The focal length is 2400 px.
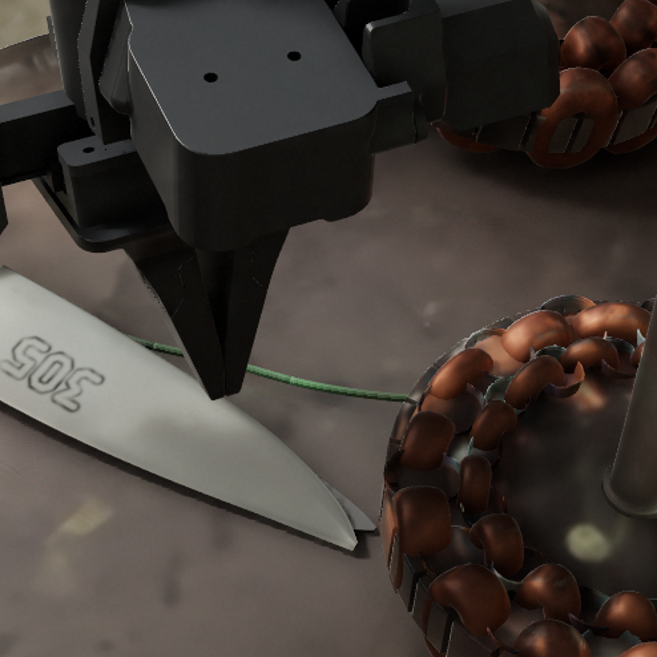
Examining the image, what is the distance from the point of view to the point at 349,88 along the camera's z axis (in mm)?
532

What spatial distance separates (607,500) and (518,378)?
0.140ft

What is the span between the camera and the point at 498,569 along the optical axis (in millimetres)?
622

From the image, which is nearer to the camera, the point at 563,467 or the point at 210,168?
the point at 210,168

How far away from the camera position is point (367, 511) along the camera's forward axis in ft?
2.272

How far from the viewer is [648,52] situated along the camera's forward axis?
0.765 metres

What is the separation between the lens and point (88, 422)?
706 millimetres

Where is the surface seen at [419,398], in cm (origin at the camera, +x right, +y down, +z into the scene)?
(2.5, 1.9, 66.2)

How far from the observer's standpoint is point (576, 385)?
2.174ft

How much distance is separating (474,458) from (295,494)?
0.236ft

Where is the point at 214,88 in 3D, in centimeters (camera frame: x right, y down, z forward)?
(-2.5, -5.3, 53.0)

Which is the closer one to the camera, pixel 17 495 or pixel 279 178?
pixel 279 178

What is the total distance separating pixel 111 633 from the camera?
663 millimetres

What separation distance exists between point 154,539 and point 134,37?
0.629 ft

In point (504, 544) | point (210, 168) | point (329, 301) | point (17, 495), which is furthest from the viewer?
point (329, 301)

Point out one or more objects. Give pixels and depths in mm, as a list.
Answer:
- large steel shears (133, 414): 707 mm
- loose green wire (396, 398): 719 mm

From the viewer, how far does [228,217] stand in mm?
532

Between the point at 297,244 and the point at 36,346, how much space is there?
0.311ft
